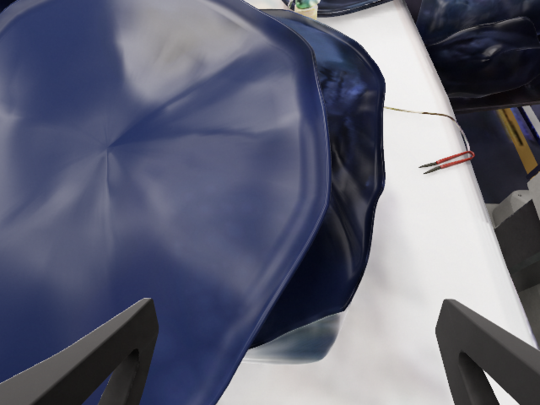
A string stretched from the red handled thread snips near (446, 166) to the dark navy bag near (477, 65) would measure 14.6 in.
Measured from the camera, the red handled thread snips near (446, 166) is 24.4 in away.
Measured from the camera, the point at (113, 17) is 14.3 in away.
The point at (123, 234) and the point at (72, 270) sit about 1.8 in from each other.
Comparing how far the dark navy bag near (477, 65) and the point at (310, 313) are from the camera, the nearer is the point at (310, 313).
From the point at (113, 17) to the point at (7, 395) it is 15.4 in.
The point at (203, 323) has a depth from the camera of 9.4 in.
